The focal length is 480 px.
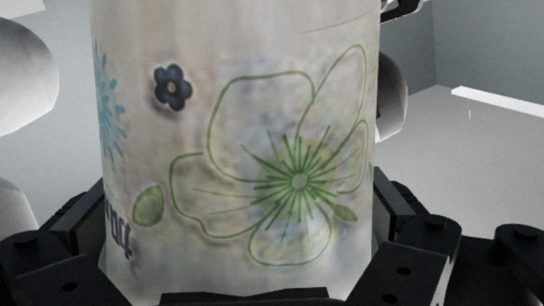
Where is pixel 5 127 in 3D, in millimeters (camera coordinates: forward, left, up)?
(455, 254, 24)

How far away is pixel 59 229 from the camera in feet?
0.36

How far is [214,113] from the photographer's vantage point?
0.07 m

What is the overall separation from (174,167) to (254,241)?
0.065ft

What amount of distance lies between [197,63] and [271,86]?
0.038 feet

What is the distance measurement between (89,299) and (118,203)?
0.02 m

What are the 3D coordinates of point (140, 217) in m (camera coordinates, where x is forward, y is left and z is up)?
(0.090, 0.025, -0.012)

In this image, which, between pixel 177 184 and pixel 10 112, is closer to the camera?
pixel 177 184

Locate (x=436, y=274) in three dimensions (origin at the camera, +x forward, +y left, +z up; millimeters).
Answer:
(83, -28, -21)

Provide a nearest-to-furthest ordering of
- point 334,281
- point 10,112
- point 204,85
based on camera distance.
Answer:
point 204,85 → point 334,281 → point 10,112

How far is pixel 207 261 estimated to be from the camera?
0.09 meters

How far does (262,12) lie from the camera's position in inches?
2.63

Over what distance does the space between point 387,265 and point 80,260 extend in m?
0.06

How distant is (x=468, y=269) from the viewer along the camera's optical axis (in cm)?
10.6

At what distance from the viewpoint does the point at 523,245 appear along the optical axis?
0.336 ft

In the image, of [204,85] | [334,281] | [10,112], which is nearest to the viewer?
[204,85]

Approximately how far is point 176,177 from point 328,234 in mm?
32

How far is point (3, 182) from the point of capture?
410 millimetres

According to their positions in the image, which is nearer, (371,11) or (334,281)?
(371,11)

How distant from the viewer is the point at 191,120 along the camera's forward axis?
0.246 feet

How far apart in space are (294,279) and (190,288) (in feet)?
0.07

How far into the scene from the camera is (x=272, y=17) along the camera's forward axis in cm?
6.8
